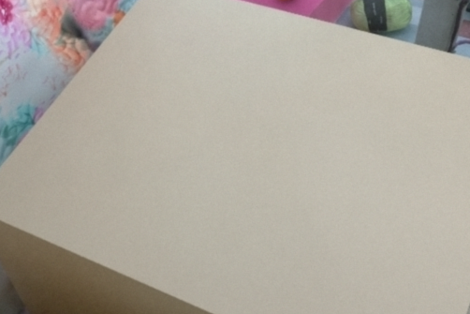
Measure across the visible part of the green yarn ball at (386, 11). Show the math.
Physical span ≈ 12.1 cm
Opposite edges: (351, 17), (411, 8)
Span in pixels = √((411 - 351)² + (17 - 8)²) = 61 px
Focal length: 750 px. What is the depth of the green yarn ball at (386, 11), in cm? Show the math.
Depth = focal length × physical span / span in pixels = 750 × 12.1 / 61 = 148.8 cm
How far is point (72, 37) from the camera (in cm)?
111.8
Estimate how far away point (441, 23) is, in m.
1.110
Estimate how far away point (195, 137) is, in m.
0.931
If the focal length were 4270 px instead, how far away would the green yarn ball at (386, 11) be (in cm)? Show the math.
Depth = focal length × physical span / span in pixels = 4270 × 12.1 / 61 = 847.0 cm
